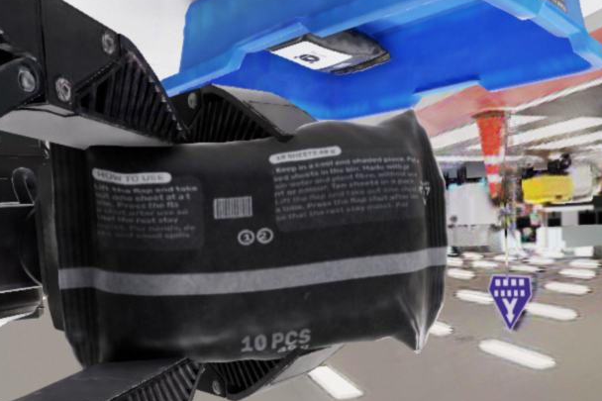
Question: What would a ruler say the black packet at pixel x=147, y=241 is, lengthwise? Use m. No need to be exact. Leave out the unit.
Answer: 0.13

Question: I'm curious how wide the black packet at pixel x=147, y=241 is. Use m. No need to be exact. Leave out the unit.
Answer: 0.07

